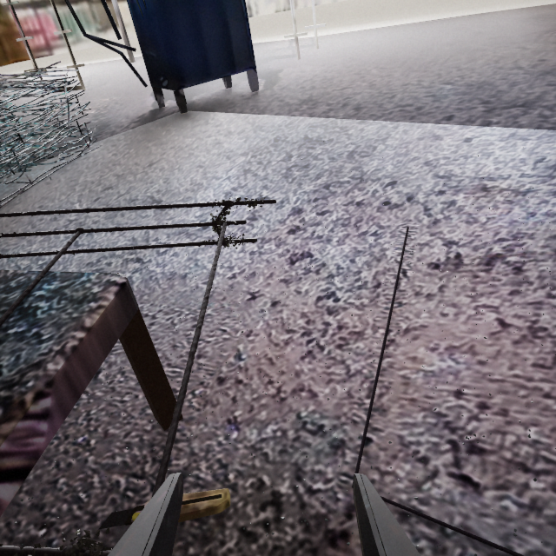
The yellow utility knife near (x=189, y=503) lies at roughly 485mm from the camera.
A straight line from the point at (x=79, y=356) to the point at (x=379, y=552) would be 333mm long.
In this image, the depth of the low bench near (x=38, y=330) is roughly 382mm.
Of the point at (x=79, y=356) and the point at (x=138, y=548), the more remote from the camera is the point at (x=79, y=356).
The camera is separated from the point at (x=381, y=522) by 92mm.
